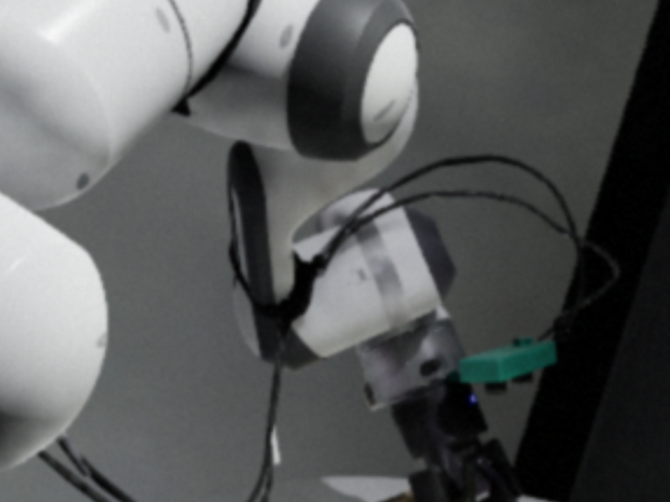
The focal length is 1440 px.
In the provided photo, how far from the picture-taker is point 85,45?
2.088ft

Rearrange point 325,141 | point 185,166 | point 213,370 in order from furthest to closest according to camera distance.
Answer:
point 213,370 → point 185,166 → point 325,141

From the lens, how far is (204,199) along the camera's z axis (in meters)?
1.712

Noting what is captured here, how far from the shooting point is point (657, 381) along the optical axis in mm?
2210

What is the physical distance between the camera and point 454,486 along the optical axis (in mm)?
1227

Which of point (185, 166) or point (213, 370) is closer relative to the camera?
point (185, 166)

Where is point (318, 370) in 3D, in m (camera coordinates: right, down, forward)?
(-0.021, 0.156, 1.891)

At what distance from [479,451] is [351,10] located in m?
0.601

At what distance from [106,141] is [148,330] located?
3.592ft

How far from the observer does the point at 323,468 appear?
1951mm

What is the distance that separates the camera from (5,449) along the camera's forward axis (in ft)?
1.752

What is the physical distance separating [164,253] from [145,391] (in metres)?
0.176

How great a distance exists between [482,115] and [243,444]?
20.84 inches

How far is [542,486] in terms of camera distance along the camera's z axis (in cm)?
225.2

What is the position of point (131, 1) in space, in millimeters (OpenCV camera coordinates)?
(-92, -113, 660)

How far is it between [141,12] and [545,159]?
4.505 feet

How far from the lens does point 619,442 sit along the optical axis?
89.01 inches

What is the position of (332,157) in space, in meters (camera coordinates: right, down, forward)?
(-0.001, -0.052, 0.811)

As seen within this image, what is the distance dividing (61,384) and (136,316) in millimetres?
1189

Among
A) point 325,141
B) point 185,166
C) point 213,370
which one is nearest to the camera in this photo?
point 325,141

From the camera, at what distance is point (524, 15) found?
1879 millimetres
